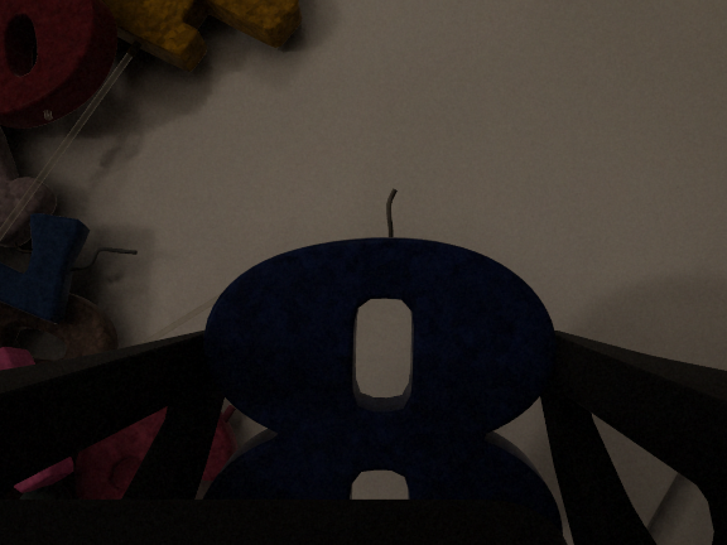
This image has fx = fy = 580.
how far the dark blue number @ column 266, row 333 from the dark yellow number candle @ column 159, row 32
I need it in inches. Answer: roughly 5.5 inches
Estimate the camera's range to the small number candle @ column 4, row 187. I need it in inches. Answer: roughly 7.7 inches
Order the surface at column 35, row 377 and the surface at column 348, row 59 by distance to the camera: which is closest? Answer: the surface at column 35, row 377
Is it the dark yellow number candle @ column 159, row 32 or the dark blue number @ column 266, row 333 that's farther from the camera? Answer: the dark yellow number candle
What distance separates the surface at column 696, row 345 from the camera? I need it in inches. Answer: roughly 7.0 inches
